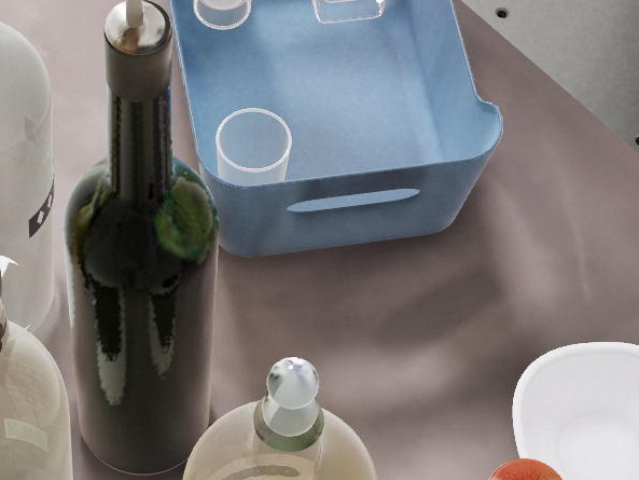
Report the depth value at the green wine bottle @ 165,360. Give it in inches. 40.6
Report the depth value at point 318,94. Give it in inches. 50.1
Report the depth value at point 296,219. Give it in inches. 45.8
Report the depth value at point 327,31. Give it in inches. 51.0
Report the depth value at point 523,31. Give it in inches. 77.4
Report the depth value at point 176,421. Give it in inches. 43.0
Depth estimate for point 44,210, please. Give it in inches. 42.7
